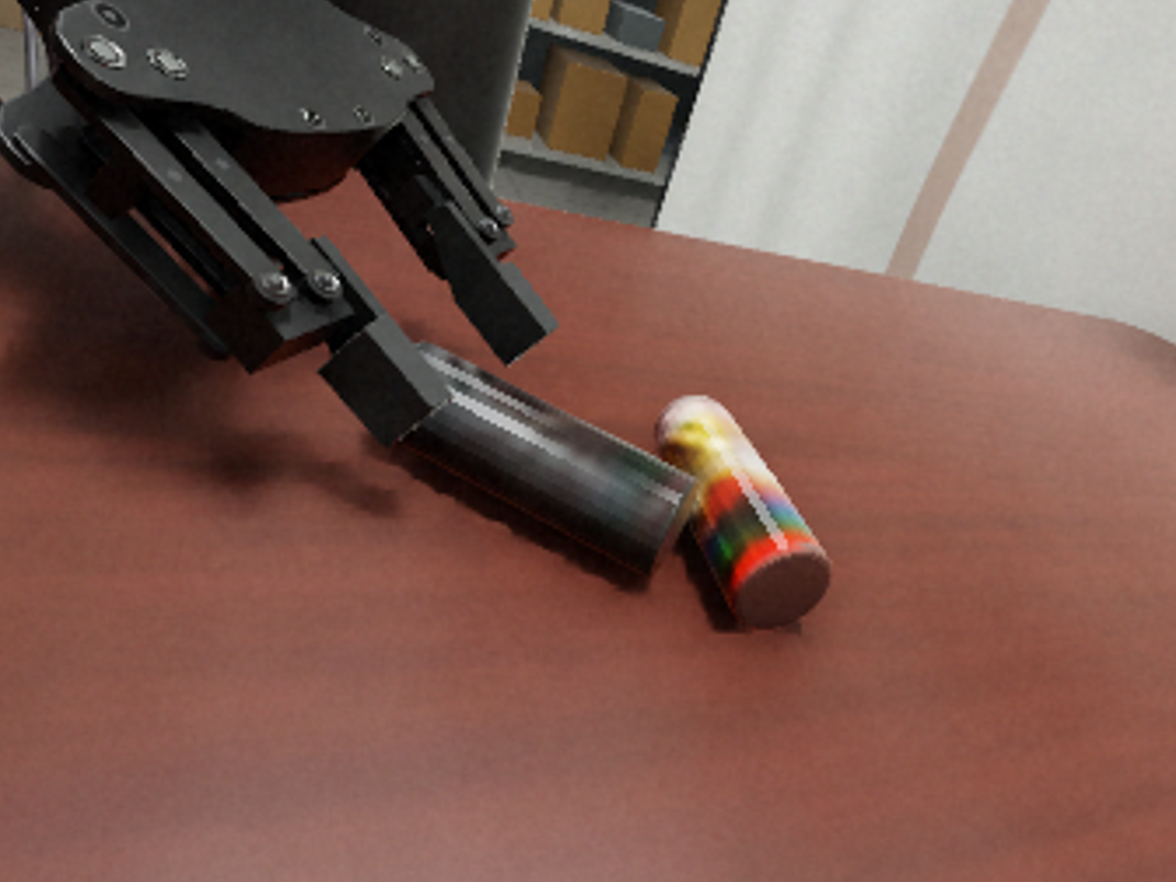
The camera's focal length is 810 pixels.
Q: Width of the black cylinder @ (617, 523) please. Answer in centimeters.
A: 2.9
